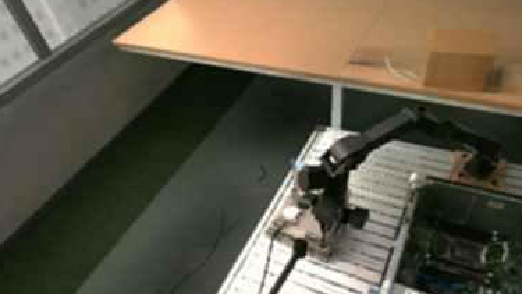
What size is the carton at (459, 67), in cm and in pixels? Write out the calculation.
Actual size ≈ 24.3 cm
Edges: (457, 89), (463, 30)
Apparent size = √((463 - 457)² + (89 - 30)²) = 59 px
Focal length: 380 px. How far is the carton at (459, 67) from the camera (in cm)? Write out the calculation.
Distance from the camera = focal length · actual size / apparent size = 380 · 24.3 / 59 = 156.5 cm
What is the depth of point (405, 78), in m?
1.732
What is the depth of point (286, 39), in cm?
212.4
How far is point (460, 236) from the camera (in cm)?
104.2
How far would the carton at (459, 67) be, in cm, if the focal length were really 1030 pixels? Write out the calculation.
Distance from the camera = focal length · actual size / apparent size = 1030 · 24.3 / 59 = 424.2 cm
